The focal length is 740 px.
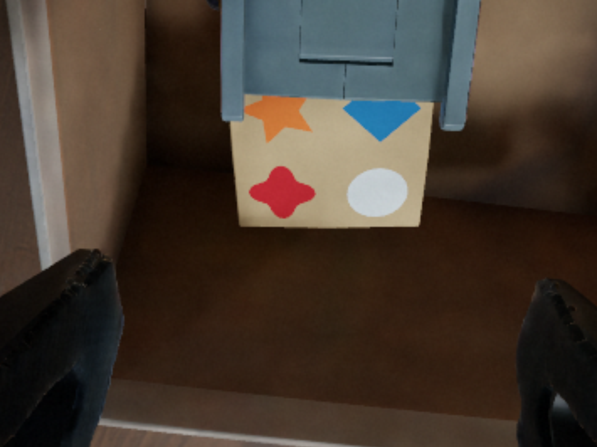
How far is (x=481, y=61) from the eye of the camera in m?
0.22

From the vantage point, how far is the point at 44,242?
0.452 feet

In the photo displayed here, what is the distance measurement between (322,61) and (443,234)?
0.388ft

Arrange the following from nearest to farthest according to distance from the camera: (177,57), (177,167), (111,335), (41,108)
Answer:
(111,335) → (41,108) → (177,57) → (177,167)

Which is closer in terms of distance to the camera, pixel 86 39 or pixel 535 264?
pixel 86 39

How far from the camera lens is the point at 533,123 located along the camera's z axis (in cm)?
23.4

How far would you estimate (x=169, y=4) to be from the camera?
211mm

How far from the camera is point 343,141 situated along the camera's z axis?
18.1cm

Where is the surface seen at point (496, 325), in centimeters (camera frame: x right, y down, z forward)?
(5.7, 2.9, 21.4)

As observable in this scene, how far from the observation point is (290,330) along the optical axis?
0.20 metres

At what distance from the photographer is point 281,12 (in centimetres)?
13.2

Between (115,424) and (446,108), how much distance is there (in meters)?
0.11

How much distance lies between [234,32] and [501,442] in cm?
12.1

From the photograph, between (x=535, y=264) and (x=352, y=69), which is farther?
(x=535, y=264)

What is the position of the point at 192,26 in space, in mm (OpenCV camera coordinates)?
(-31, -58, 215)

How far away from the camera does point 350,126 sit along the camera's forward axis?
178mm

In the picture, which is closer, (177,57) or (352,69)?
(352,69)

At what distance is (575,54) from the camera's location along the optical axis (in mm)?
219

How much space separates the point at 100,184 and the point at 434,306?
10.1 centimetres

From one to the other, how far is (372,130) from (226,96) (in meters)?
0.05

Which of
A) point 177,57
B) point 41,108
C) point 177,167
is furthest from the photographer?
point 177,167

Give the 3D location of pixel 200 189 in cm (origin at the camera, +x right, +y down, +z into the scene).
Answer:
(-3.2, -1.1, 24.2)
